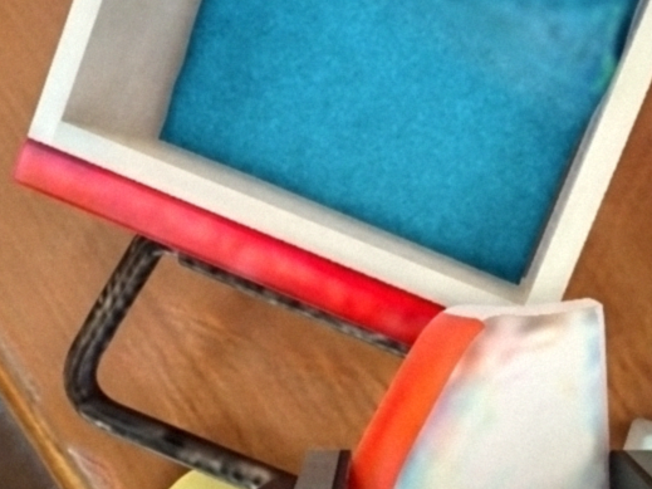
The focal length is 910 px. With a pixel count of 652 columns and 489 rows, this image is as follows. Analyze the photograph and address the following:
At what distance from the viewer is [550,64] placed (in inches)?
7.73

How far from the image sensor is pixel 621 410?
0.809 feet

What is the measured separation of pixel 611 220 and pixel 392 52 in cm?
8.1

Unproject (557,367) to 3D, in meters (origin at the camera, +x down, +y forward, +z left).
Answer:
(0.019, 0.136, -0.035)

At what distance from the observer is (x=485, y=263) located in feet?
0.67

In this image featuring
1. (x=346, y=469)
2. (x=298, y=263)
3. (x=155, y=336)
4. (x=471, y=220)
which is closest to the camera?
(x=346, y=469)

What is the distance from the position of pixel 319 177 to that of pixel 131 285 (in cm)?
5.5

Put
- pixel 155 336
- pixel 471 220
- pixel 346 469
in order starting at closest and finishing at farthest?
pixel 346 469
pixel 471 220
pixel 155 336

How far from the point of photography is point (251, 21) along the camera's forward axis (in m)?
0.22

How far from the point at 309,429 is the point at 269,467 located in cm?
3.8

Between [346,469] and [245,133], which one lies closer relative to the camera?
[346,469]

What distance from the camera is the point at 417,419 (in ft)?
0.40

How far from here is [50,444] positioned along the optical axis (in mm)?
285

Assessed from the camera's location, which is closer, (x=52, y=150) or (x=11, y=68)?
(x=52, y=150)

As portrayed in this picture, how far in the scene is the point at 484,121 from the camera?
0.20 metres

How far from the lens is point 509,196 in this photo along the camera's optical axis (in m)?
0.20

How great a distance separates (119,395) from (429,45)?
0.14 meters

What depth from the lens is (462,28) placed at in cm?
20.5

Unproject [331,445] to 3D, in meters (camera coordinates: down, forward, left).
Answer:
(0.059, 0.265, -0.002)

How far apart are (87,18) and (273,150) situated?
0.182ft

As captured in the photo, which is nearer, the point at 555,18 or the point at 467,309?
the point at 467,309

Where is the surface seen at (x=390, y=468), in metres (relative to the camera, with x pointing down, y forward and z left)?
(0.030, 0.120, -0.009)
